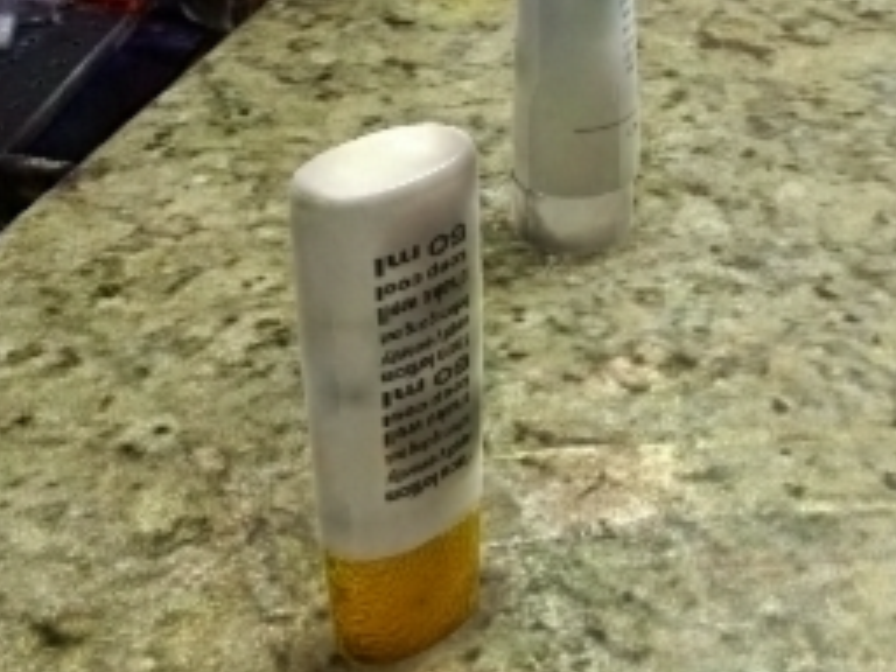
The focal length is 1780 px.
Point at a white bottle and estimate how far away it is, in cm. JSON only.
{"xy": [372, 204], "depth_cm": 32.5}
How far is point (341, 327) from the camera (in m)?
0.339
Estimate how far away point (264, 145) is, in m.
0.602
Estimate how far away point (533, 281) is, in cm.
52.7
